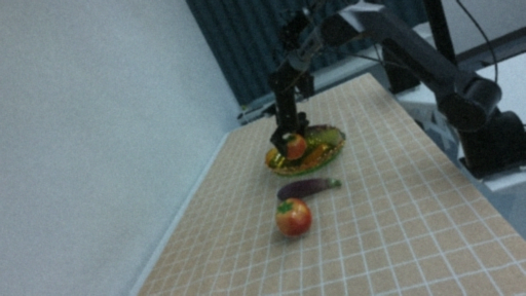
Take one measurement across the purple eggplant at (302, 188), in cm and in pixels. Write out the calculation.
Physical size ≈ 15.9 cm
Edge pixels: (276, 195), (338, 180)
Apparent size = sqrt((338 - 276)^2 + (195 - 180)^2) = 64 px
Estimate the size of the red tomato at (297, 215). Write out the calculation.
Physical size ≈ 7.6 cm
Edge pixels: (277, 226), (310, 209)
Apparent size = sqrt((310 - 277)^2 + (226 - 209)^2) = 37 px
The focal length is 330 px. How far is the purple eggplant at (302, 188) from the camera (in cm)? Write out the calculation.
Distance from the camera = focal length * physical size / apparent size = 330 * 15.9 / 64 = 82.0 cm
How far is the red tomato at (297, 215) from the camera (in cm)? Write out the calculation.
Distance from the camera = focal length * physical size / apparent size = 330 * 7.6 / 37 = 67.8 cm
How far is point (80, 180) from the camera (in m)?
0.804
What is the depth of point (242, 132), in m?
1.644
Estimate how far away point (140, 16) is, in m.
1.396
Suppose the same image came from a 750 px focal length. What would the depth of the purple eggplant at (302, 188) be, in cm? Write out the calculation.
Distance from the camera = focal length * physical size / apparent size = 750 * 15.9 / 64 = 186.3 cm
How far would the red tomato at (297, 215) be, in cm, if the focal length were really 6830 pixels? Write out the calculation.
Distance from the camera = focal length * physical size / apparent size = 6830 * 7.6 / 37 = 1402.9 cm
